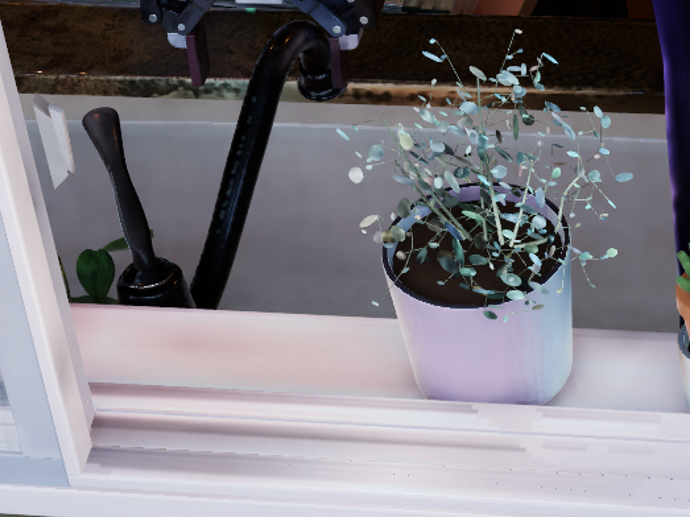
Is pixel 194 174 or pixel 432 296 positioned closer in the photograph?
pixel 432 296

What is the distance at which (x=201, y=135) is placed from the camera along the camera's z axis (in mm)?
2854

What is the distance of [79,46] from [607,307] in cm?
43.5

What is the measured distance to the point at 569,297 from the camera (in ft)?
6.94

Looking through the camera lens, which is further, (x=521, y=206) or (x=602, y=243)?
(x=602, y=243)

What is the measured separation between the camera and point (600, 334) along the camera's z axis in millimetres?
2178

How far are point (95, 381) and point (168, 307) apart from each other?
0.228 feet

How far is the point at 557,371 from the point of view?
2130 millimetres

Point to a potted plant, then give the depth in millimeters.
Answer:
(465, 304), 2083 millimeters

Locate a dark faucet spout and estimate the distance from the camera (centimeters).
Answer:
(312, 52), 246.2 centimeters

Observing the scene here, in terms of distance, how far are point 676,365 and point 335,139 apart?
2.363ft

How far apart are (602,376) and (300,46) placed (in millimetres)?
385

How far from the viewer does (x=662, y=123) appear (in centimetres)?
277.2

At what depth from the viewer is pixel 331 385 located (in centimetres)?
217.4

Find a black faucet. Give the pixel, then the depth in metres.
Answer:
(168, 286), 2.322 metres

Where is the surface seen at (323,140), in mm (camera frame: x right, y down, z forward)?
(-15, -86, 2833)

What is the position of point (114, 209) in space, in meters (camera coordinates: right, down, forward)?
(-0.173, -0.037, 2.917)

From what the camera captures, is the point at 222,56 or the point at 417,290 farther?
the point at 222,56

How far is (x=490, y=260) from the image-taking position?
6.911 feet

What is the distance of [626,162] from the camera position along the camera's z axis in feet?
9.13
